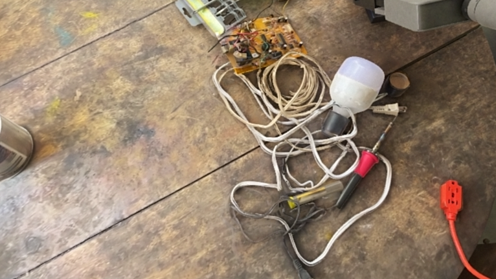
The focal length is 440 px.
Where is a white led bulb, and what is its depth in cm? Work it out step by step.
Position in the image: (347, 81)
Edges: (343, 106), (370, 61)
Apparent size = √((370 - 343)² + (106 - 61)²) = 52 px
Real size ≈ 9.4 cm
Distance from the camera = focal length × real size / apparent size = 440 × 9.4 / 52 = 79.5 cm
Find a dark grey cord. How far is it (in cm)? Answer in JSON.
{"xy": [302, 277], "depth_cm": 73.6}
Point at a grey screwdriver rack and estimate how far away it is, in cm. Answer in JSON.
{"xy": [192, 3], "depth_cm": 96.9}
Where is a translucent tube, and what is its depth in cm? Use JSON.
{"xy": [305, 198], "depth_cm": 78.3}
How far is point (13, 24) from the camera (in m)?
1.026
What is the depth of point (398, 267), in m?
0.742
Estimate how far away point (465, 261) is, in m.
0.709
